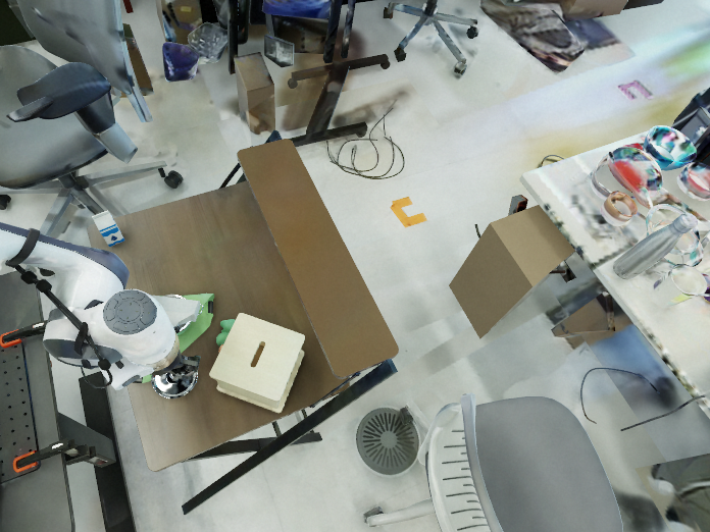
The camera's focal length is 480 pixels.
| the spot at pixel (181, 166) observed depth | 7.1 ft |
| farther item, the light grey chair at (536, 490) vs the grey office chair at (29, 139) | The grey office chair |
| depth to the wooden box at (261, 373) | 3.1 ft |
| the blue white milk carton at (111, 238) compared to the spot at pixel (470, 230), nearer | The blue white milk carton at (111, 238) |
| nearer item, the spot at pixel (155, 118) vs the spot at pixel (598, 349) | The spot at pixel (598, 349) |
| camera depth of the spot at pixel (41, 14) | 5.0 ft |
| the spot at pixel (16, 432) or the spot at pixel (26, 81) farther away | The spot at pixel (26, 81) |
